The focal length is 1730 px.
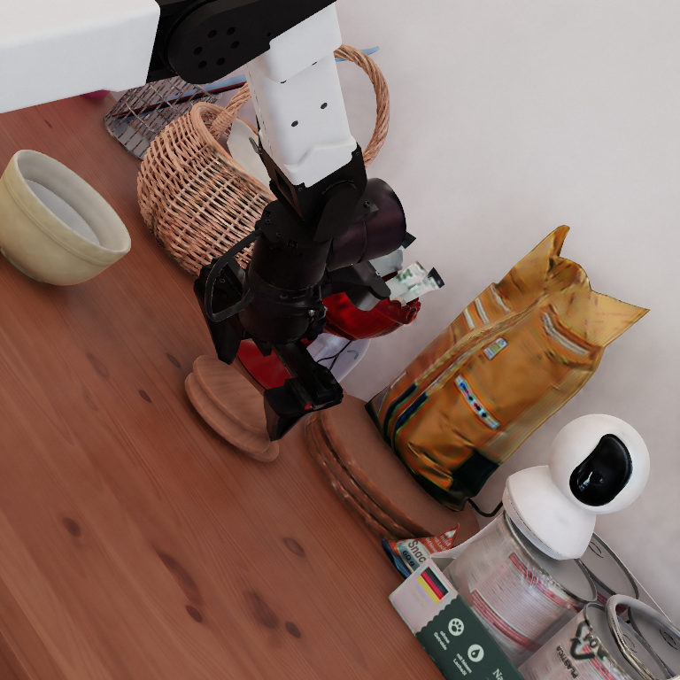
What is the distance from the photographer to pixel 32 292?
1.337 m

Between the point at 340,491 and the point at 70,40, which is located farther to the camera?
the point at 340,491

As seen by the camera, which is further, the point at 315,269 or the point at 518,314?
the point at 518,314

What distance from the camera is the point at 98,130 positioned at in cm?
176.4

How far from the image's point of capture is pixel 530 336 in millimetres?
1512

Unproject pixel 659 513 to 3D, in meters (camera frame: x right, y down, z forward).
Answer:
(0.287, 0.156, 1.554)

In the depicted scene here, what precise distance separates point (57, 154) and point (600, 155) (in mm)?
508

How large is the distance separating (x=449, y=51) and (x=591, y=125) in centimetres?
17.2

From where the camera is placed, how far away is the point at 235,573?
122.7 cm

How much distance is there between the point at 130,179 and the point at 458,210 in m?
0.327

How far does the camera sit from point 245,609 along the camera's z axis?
1.197 meters

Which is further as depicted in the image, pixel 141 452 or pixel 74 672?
pixel 141 452

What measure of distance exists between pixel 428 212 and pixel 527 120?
0.132m

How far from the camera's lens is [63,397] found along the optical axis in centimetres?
123.7

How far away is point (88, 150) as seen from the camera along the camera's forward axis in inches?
66.65

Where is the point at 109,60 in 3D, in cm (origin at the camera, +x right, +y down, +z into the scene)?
(-13.5, -16.3, 101.2)

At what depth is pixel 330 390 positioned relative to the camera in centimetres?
134.8
